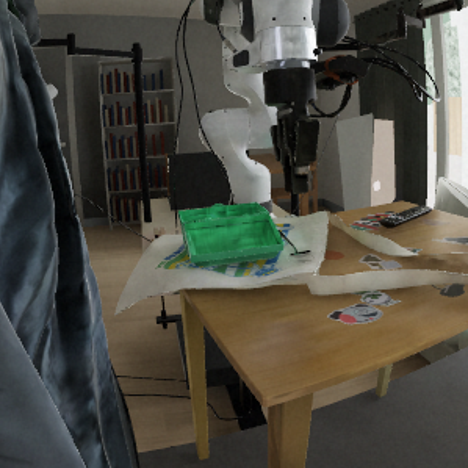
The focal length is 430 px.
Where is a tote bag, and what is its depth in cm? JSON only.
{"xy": [157, 260], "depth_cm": 66.4}
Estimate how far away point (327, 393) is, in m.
1.64
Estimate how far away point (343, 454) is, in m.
0.80
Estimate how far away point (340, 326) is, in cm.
42.8
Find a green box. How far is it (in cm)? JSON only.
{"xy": [218, 234], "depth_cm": 66.9}
